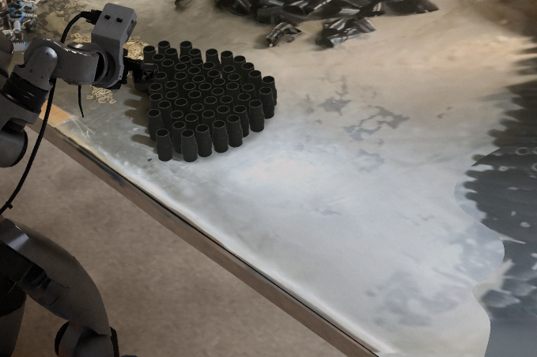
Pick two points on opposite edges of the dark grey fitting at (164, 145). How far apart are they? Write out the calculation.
Physical size ≈ 5.3 cm
Opposite edges: (162, 128), (166, 161)
Size in pixels = √((166 − 162)² + (161 − 128)²) = 33 px
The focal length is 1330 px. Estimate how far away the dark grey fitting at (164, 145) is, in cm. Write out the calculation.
Distance from the camera = focal length × physical size ÷ size in pixels = 1330 × 5.3 ÷ 33 = 213.6 cm
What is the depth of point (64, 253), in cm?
230.2
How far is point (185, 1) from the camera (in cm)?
243.7
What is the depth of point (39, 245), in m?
2.241
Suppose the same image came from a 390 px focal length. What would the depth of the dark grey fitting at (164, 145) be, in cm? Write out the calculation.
Distance from the camera = focal length × physical size ÷ size in pixels = 390 × 5.3 ÷ 33 = 62.6 cm
